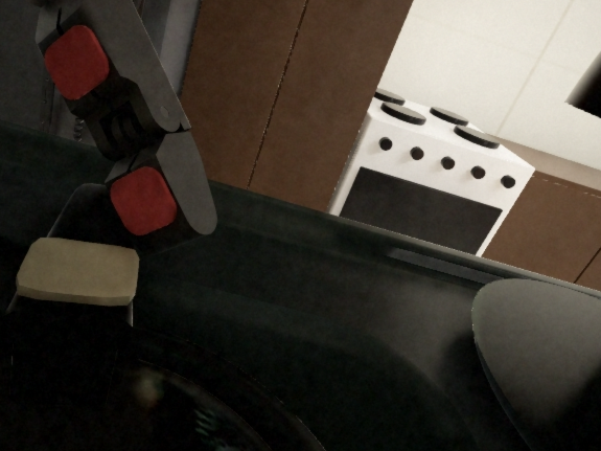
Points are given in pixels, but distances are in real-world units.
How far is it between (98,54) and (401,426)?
0.240 m

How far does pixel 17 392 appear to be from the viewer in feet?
0.587

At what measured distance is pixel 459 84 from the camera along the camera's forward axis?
70.02 inches

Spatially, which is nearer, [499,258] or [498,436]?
[498,436]

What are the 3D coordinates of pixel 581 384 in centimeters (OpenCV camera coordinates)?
(15.0, 8.4, 25.2)

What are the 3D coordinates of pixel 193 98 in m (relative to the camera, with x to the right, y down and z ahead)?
(-0.305, -0.361, 1.191)

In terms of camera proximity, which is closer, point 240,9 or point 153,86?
point 153,86

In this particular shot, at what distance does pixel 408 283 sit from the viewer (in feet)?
1.076

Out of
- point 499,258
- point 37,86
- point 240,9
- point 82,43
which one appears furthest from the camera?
point 499,258

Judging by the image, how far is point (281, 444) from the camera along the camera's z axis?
18.8 centimetres

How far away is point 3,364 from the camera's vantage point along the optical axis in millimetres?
174

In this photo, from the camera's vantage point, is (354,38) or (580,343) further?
(354,38)

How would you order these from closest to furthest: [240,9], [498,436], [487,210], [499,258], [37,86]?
1. [498,436]
2. [37,86]
3. [240,9]
4. [487,210]
5. [499,258]

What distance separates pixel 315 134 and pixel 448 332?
1.030 m

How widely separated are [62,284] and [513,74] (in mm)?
1969

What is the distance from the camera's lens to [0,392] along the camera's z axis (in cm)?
18.0

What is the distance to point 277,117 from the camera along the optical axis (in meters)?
1.232

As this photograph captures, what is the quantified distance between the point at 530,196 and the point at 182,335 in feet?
5.075

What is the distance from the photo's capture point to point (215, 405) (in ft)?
0.626

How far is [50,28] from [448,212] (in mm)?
1343

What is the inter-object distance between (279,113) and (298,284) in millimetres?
1016

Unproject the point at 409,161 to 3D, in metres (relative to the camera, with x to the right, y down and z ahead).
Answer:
(0.324, -0.194, 1.321)

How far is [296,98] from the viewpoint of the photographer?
120.9 cm
